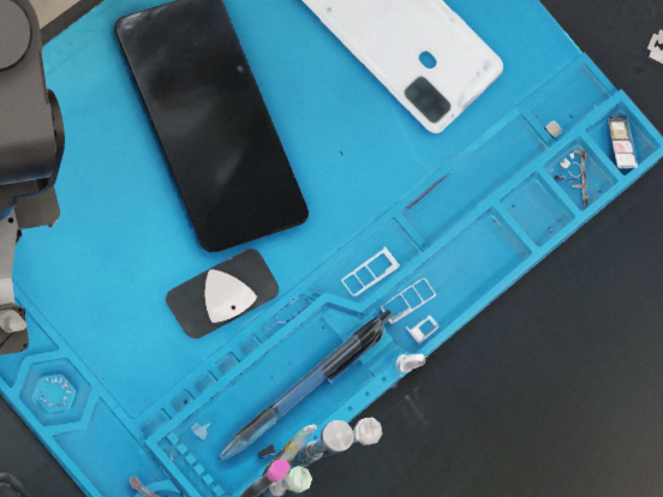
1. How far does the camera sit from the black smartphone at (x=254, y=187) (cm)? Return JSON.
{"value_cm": 195}
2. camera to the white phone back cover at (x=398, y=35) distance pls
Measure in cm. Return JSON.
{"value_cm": 201}
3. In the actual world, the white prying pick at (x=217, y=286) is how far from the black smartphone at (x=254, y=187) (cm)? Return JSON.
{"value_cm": 7}
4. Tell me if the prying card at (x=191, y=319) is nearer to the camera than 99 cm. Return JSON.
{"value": false}
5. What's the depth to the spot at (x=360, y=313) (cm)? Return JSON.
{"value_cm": 195}
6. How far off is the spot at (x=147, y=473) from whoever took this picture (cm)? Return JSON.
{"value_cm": 189}
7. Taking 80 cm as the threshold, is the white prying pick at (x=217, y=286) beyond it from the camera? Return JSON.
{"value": true}
